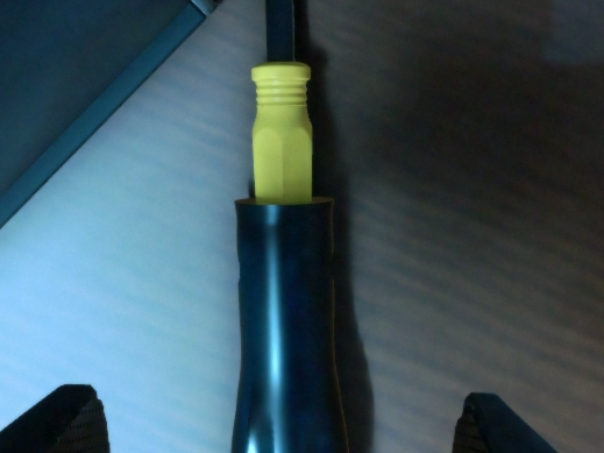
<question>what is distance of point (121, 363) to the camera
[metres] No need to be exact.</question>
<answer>0.15 metres</answer>
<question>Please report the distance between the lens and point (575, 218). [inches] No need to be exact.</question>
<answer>6 inches</answer>
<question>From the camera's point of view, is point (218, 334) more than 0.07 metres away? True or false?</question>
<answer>true</answer>
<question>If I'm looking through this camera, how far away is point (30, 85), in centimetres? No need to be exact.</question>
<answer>10 centimetres</answer>
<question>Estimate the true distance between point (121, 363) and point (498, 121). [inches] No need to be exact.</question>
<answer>3 inches</answer>
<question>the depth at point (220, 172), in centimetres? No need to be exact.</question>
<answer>15 centimetres</answer>
